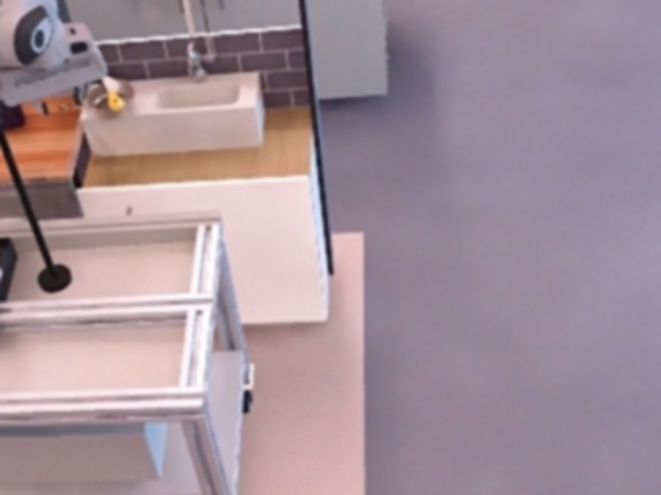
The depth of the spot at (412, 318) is 2.4 m.
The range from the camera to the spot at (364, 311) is 2.4 m.
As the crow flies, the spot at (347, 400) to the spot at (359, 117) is 0.9 m.
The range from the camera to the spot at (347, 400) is 2.2 m.
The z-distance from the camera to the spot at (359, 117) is 2.9 m.
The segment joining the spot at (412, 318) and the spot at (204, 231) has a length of 0.7 m.
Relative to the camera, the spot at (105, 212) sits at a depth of 2.1 m.
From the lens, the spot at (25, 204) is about 1.7 m away.
